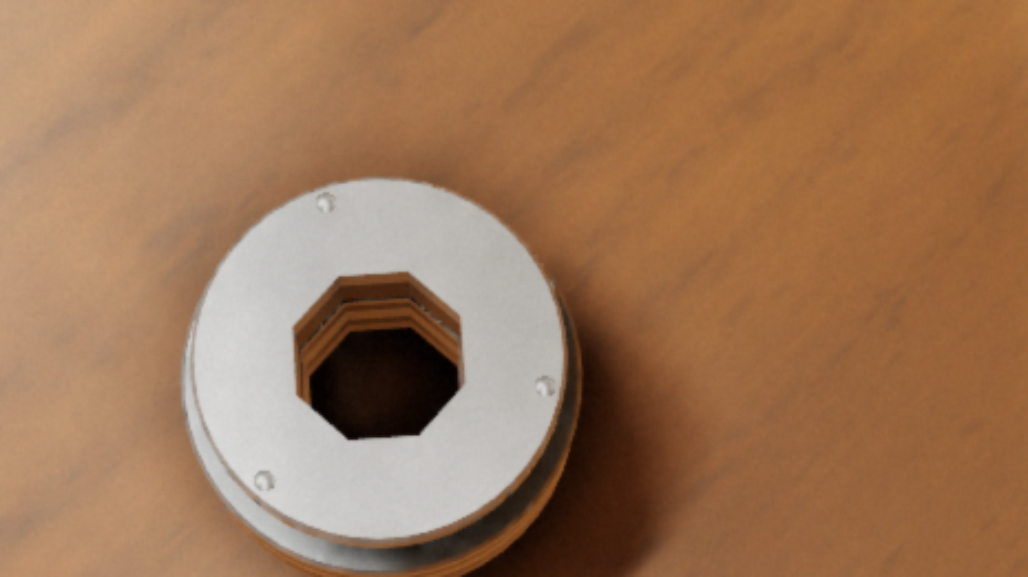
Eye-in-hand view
The silver grooved cylinder sits 13.2 cm from the camera.
Edge to edge, the silver grooved cylinder spans 2.7 cm.
